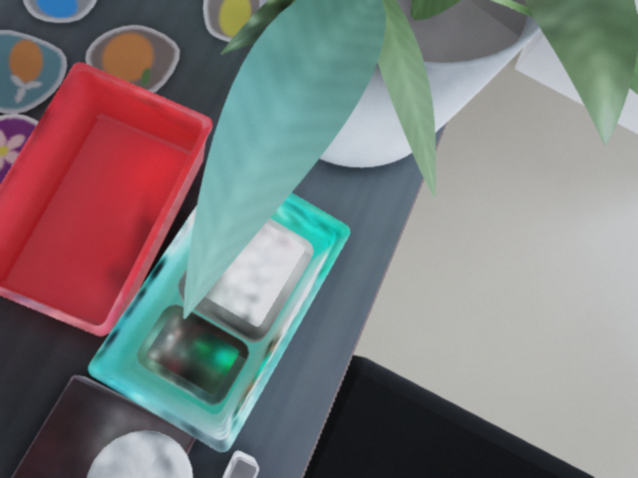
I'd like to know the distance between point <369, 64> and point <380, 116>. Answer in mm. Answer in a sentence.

The distance separating point <369, 64> and point <380, 116> is roughly 120 millimetres.

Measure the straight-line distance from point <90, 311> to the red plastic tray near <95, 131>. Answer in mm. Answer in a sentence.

Measured point to point, point <90, 311> and the red plastic tray near <95, 131> are 125 millimetres apart.

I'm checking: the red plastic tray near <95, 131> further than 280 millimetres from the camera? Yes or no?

Yes

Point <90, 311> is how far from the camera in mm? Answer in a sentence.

The distance from the camera to point <90, 311> is 380 millimetres.

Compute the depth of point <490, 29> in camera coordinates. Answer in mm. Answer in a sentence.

The depth at point <490, 29> is 329 millimetres.

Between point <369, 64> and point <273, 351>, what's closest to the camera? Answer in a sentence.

Out of point <369, 64> and point <273, 351>, closest to the camera is point <369, 64>.

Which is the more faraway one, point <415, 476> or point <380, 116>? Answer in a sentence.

In this photo, of point <415, 476> and point <380, 116>, the more distant one is point <415, 476>.

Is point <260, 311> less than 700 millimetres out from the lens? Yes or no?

Yes

